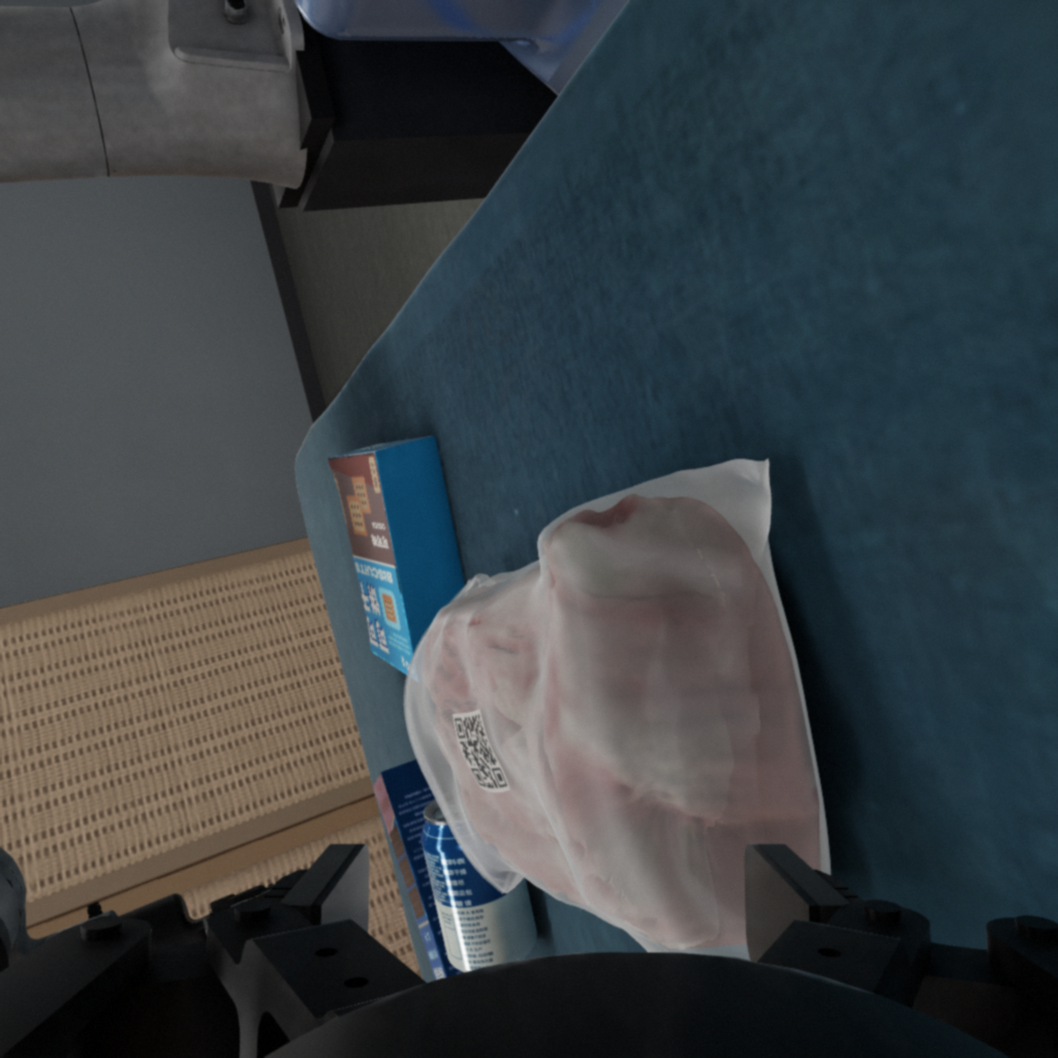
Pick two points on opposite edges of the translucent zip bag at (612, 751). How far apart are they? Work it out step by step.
True size ≈ 13.8 cm
Edges: (573, 507), (644, 949)
Apparent size = √((644 - 573)² + (949 - 507)²) = 448 px
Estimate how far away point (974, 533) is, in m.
0.214
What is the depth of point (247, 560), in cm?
157.1
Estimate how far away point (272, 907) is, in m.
0.122
